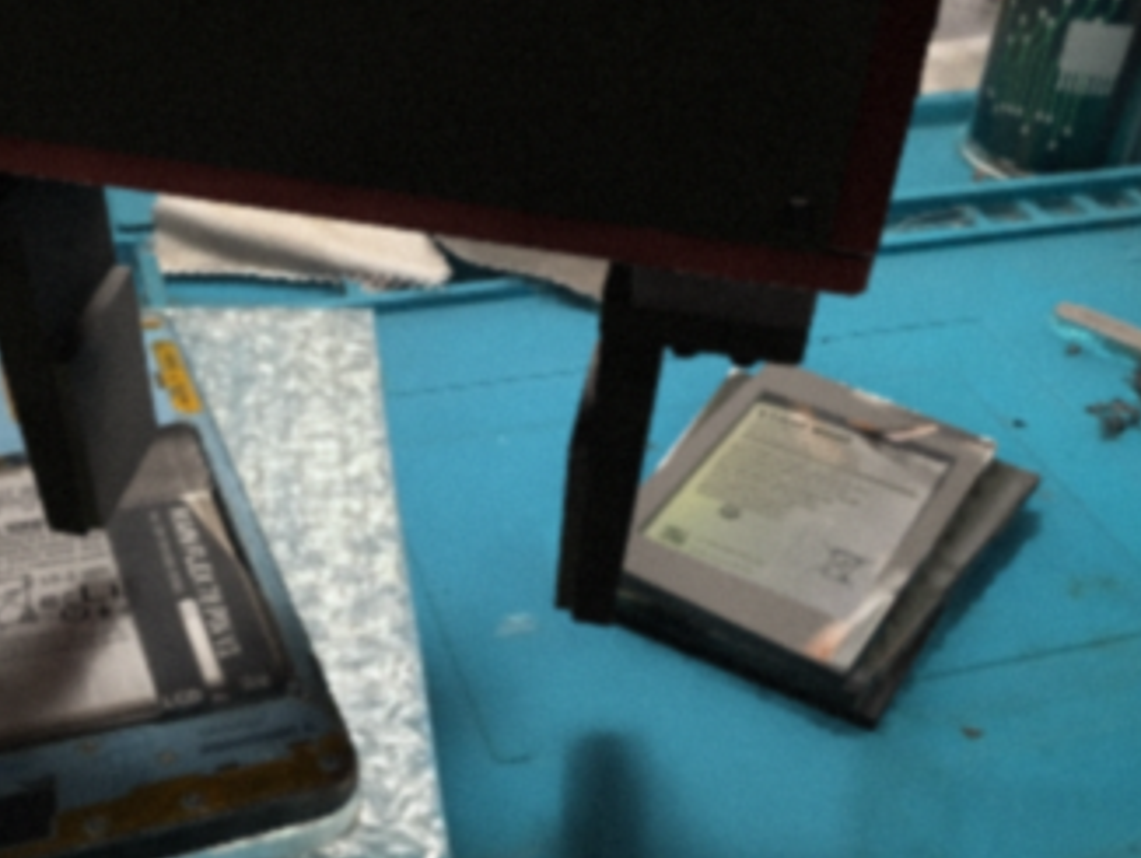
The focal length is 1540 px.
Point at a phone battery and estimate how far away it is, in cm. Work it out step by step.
Location: (782, 569)
Edge pixels: (676, 450), (923, 569)
Size in the image = √((923 − 676)² + (569 − 450)²) = 274 px
Actual size ≈ 5.9 cm
Distance from the camera = focal length × actual size / size in the image = 1540 × 5.9 / 274 = 33.2 cm
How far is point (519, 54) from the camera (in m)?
0.176
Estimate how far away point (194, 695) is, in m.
0.268
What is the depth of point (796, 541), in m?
0.311
